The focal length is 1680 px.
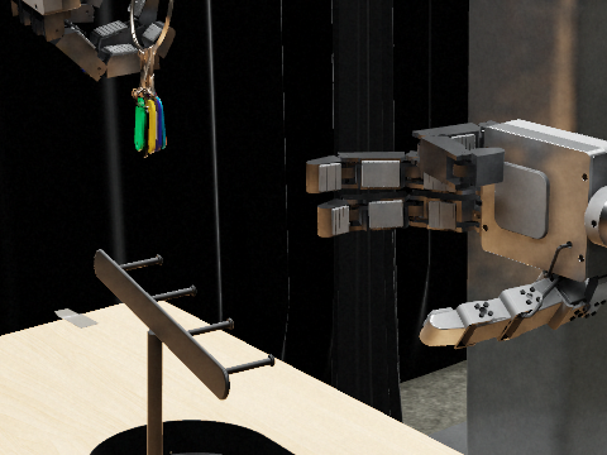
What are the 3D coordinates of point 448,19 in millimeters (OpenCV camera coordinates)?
(249, -358, 2901)

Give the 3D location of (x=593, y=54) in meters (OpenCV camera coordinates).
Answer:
(0.260, -0.155, 1.512)

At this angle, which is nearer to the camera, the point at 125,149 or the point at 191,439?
the point at 191,439

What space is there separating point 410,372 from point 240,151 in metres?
0.602

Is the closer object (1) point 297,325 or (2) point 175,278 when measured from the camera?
(2) point 175,278

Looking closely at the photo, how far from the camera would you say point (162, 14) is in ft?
8.410

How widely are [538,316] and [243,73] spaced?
1547 mm

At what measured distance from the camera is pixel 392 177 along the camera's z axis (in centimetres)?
127.8

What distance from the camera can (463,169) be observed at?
3.879 feet

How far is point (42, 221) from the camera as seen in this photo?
257.7cm

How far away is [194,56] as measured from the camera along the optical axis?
2566 mm

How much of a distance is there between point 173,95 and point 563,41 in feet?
3.881

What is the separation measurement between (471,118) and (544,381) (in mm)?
261

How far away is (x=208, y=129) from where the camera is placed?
2.609m

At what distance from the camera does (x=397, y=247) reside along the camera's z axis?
294.6 centimetres

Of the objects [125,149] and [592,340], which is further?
[125,149]

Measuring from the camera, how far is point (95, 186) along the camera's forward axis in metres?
2.556
